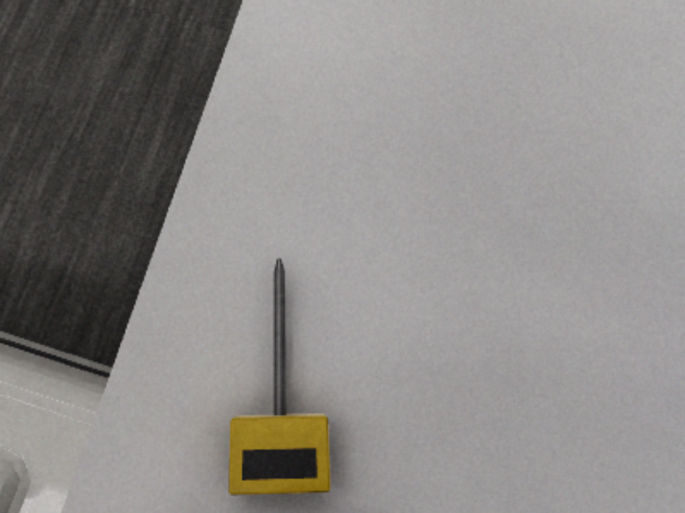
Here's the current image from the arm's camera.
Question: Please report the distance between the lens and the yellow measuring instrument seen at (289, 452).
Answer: 5.5 in

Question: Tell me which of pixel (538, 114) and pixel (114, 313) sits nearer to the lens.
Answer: pixel (538, 114)

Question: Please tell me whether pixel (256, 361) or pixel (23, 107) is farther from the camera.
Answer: pixel (23, 107)

